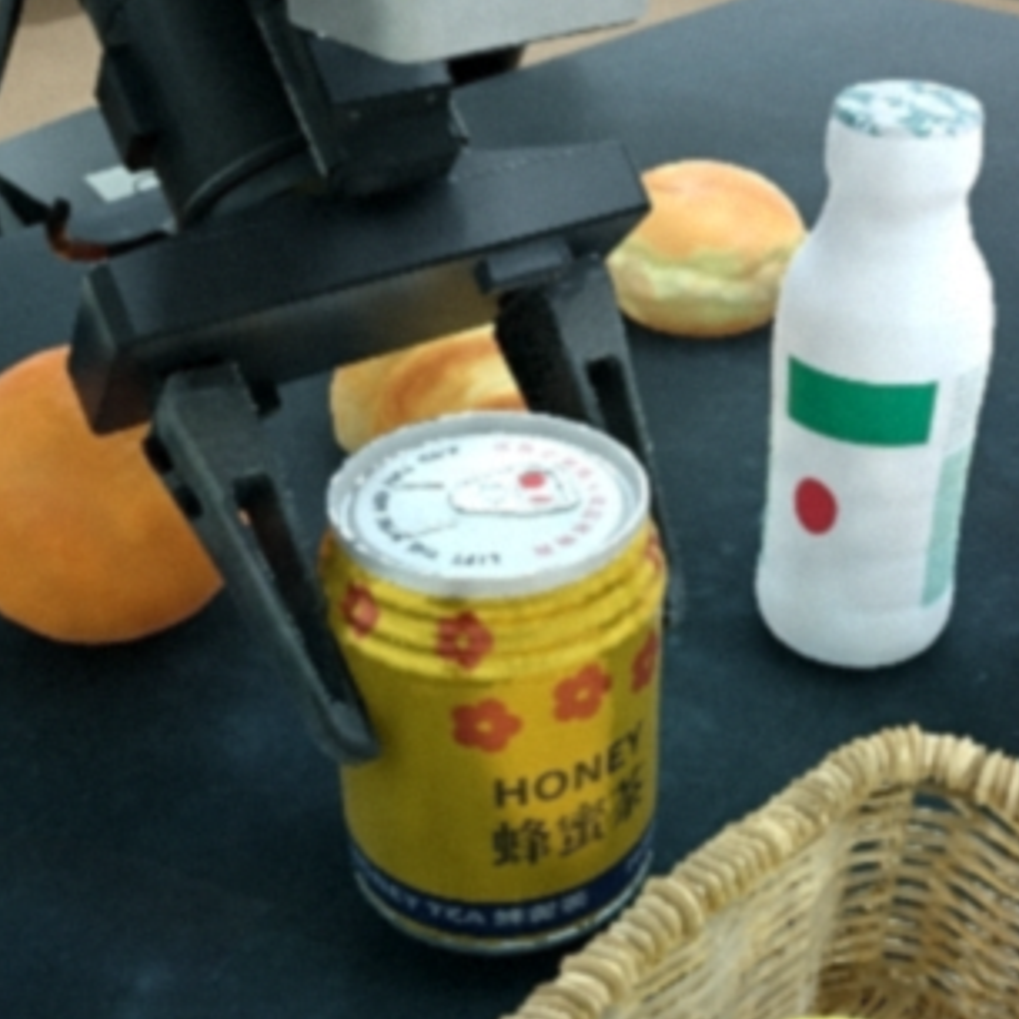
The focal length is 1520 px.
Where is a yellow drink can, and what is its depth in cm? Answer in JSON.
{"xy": [446, 639], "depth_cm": 25.3}
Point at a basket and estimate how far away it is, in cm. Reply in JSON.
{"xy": [810, 816], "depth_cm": 24.9}
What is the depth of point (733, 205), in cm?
51.5
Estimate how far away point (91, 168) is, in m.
0.75
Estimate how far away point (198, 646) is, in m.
0.39
